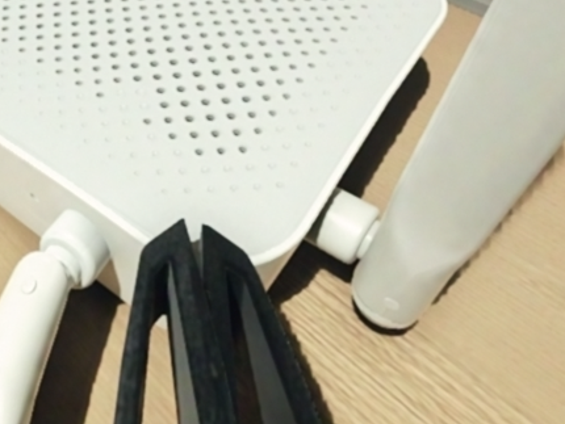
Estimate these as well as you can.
1. the depth at the point at 150,61?
approx. 118 mm
2. Checking: how far is the point at 313,386 from my camera right now?
approx. 125 mm
3. Roughly how far is the point at 313,386 from the point at 291,355 in the actual scene?
approx. 59 mm
4. Guess how far the point at 291,355 is from the lens.
approx. 69 mm
5. Does the camera see the point at 442,362 at a greater distance than the point at 37,83? True or false?
true
6. How far does the camera sit from the point at 231,269?
approx. 79 mm
